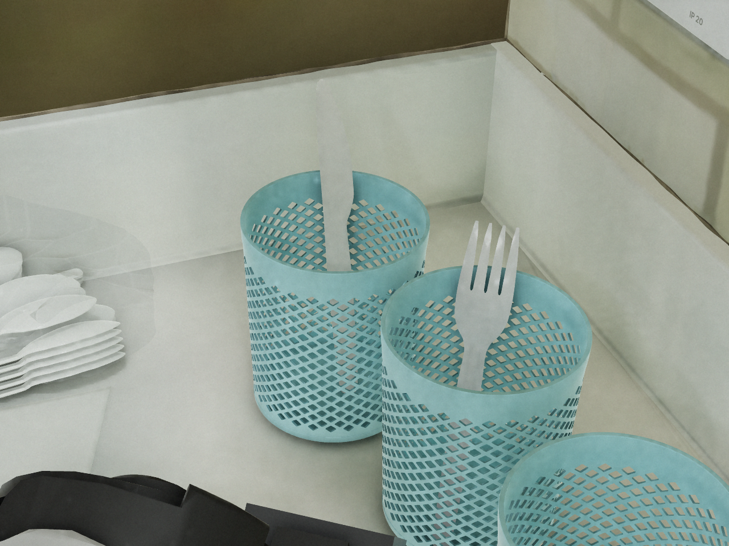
**Which is further into the scene, the white fork at 491,314 or the blue cup at 705,492?**
the white fork

**Not the pixel distance, the real one: how far is the blue cup at 705,492 from the surface at 435,460?**
11.8 centimetres

**Work out how far the surface at 435,460 is from the camera's viewpoint.**
57.5 centimetres

**Is the distance from the camera to the surface at 565,248 greater than the distance to the surface at 682,472?**
yes

**For this photo, is the surface at 426,78 or the surface at 718,164 closer to the camera?**
the surface at 718,164

**distance camera the surface at 95,215**
76.8 centimetres

**What's the distance from my viewpoint to the surface at 442,129?**
82.9 centimetres

**Based on this photo, what's the distance between the surface at 565,248 and the white fork at 491,314?**
17.9 centimetres

